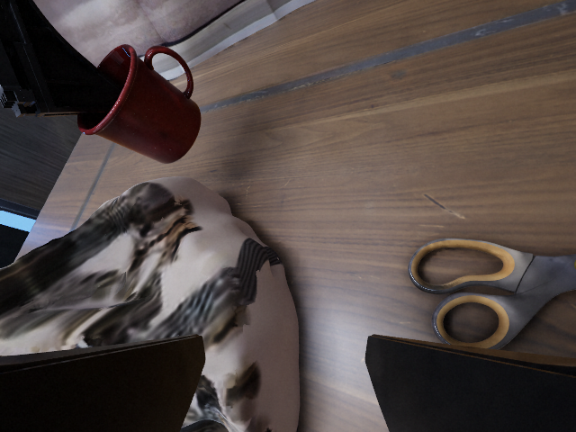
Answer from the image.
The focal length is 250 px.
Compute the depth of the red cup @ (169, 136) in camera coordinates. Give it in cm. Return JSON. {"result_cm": 25.3}
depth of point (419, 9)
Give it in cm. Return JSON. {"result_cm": 32.0}
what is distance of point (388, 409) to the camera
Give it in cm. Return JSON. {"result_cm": 7.0}
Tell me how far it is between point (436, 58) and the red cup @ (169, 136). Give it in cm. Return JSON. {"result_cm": 30.0}
